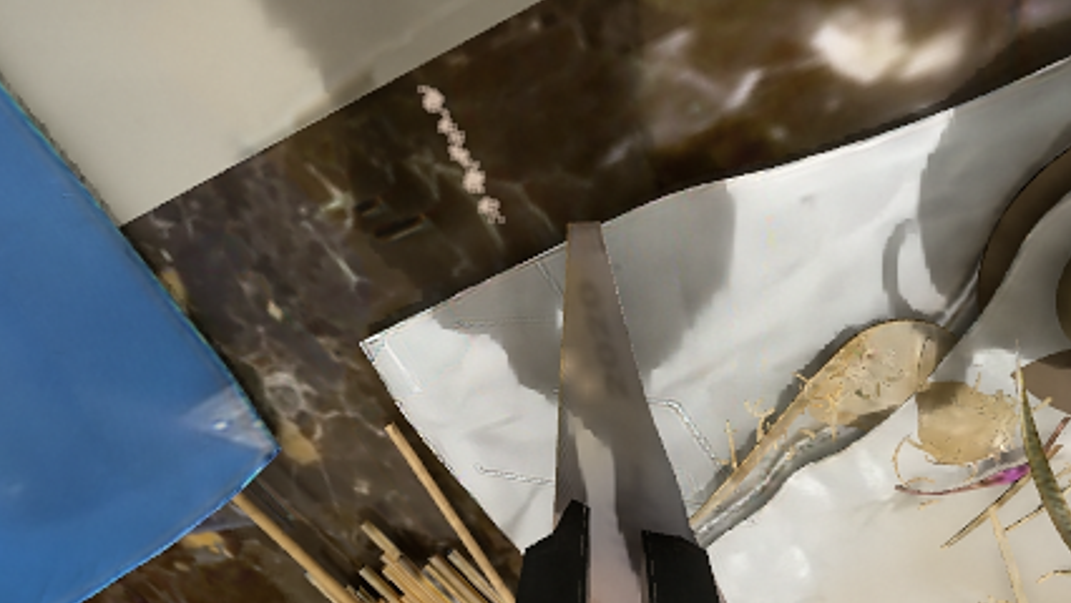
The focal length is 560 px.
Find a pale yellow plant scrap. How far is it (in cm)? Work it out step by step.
Location: (964, 413)
Edges: (838, 346), (1000, 451)
Apparent size = √((1000 − 838)² + (451 − 346)²) = 193 px
Real size ≈ 4.9 cm
Depth = focal length × real size ÷ apparent size = 560 × 4.9 ÷ 193 = 14.2 cm
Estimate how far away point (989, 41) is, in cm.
11.6
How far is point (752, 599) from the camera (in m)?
0.173
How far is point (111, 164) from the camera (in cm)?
16.9
